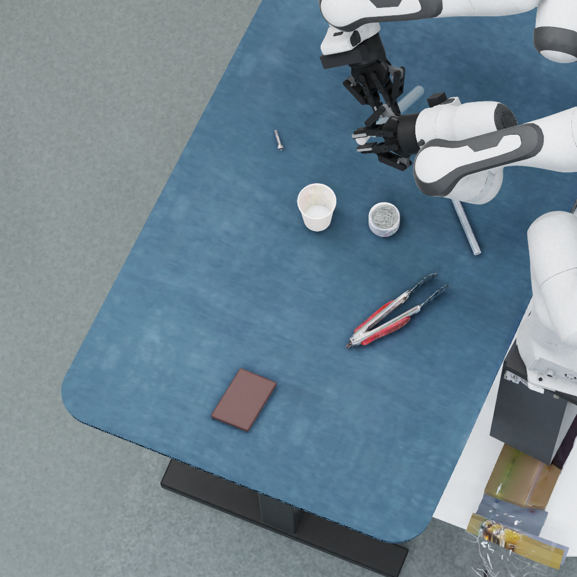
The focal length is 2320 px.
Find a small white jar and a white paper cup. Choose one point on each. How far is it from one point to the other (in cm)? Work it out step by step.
Small white jar: pixel (380, 213), depth ≈ 448.7 cm
White paper cup: pixel (320, 197), depth ≈ 449.7 cm
Difference in the image plane ≈ 12.0 cm
Depth difference = 449.7 - 448.7 = 1.0 cm
Total distance = √(difference in the image plane² + depth difference²) = √(12.0² + 1.0²) = 12.0 cm
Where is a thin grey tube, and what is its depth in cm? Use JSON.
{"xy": [473, 244], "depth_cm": 448.0}
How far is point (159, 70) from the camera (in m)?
5.47
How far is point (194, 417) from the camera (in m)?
4.38
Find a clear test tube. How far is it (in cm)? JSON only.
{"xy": [408, 103], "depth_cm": 442.5}
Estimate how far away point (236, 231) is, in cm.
451.6
